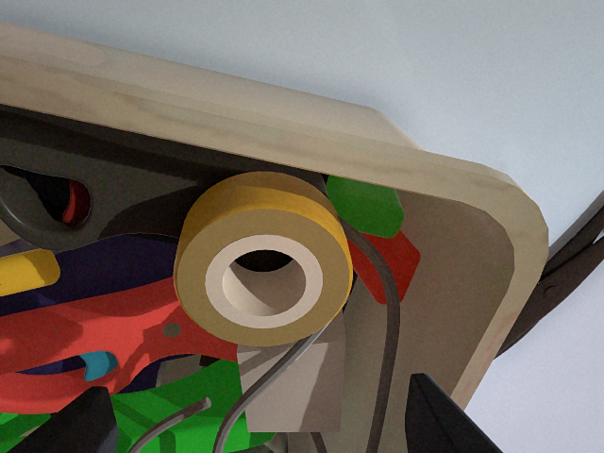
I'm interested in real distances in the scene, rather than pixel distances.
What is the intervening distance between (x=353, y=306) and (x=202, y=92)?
0.107 meters

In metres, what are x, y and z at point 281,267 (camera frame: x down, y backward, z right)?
(0.011, -0.143, -0.006)

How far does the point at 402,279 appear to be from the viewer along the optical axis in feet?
0.489

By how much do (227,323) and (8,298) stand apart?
0.088m

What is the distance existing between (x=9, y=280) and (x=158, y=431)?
0.065 meters

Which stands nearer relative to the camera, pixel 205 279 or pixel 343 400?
pixel 205 279

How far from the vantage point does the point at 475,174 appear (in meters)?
0.098

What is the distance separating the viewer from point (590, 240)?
8.02 inches

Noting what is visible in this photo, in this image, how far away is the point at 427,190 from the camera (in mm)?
98

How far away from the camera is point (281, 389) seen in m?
0.153

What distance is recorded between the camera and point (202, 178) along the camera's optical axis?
0.127 metres

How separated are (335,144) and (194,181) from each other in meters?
0.046

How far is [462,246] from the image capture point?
0.128 m

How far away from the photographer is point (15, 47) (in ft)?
0.424

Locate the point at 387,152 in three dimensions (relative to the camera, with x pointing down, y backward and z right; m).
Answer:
(-0.014, -0.096, 0.016)

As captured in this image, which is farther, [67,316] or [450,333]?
[67,316]

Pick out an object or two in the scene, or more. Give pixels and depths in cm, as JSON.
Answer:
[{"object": "cable", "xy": [158, 430], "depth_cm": 16.0}, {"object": "yellow tape roll", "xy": [325, 268], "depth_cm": 12.2}]

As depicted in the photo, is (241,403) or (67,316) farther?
(67,316)
